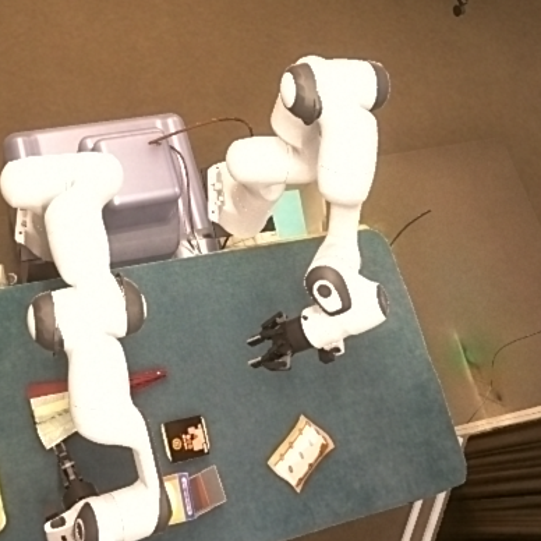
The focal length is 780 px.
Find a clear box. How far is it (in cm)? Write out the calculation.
Pixel: (201, 492)
Edge pixels: (199, 472), (211, 508)
Apparent span = √((211 − 199)² + (508 − 472)²) = 38 px
Actual span ≈ 7.7 cm
Distance = focal length × actual span / apparent span = 780 × 7.7 / 38 = 158.1 cm
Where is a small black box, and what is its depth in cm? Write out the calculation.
Pixel: (188, 430)
Edge pixels: (165, 444), (206, 434)
Apparent span = √((206 − 165)² + (444 − 434)²) = 42 px
Actual span ≈ 9.6 cm
Distance = focal length × actual span / apparent span = 780 × 9.6 / 42 = 178.3 cm
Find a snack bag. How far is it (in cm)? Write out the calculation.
Pixel: (294, 469)
Edge pixels: (282, 476), (319, 429)
Apparent span = √((319 − 282)² + (476 − 429)²) = 60 px
Actual span ≈ 14.7 cm
Distance = focal length × actual span / apparent span = 780 × 14.7 / 60 = 191.1 cm
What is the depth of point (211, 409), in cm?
186.5
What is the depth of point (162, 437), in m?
1.810
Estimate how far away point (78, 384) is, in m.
1.357
